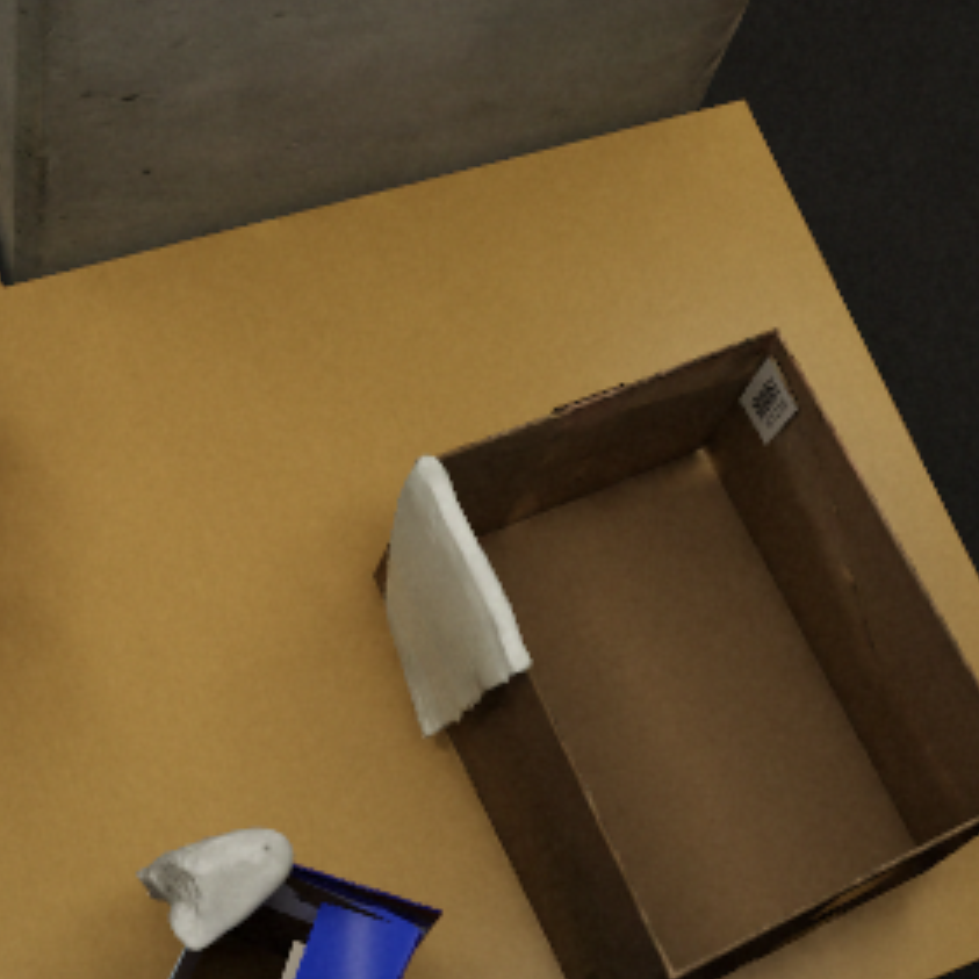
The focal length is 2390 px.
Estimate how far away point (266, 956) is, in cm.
204.8
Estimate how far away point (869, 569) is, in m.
2.131
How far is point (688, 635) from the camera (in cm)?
227.1
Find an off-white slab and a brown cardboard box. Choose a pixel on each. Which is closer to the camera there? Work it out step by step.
Off-white slab: pixel (451, 646), depth ≈ 203.5 cm
Brown cardboard box: pixel (660, 618), depth ≈ 227.2 cm
Depths: 203.5 < 227.2
Closer to the camera: off-white slab
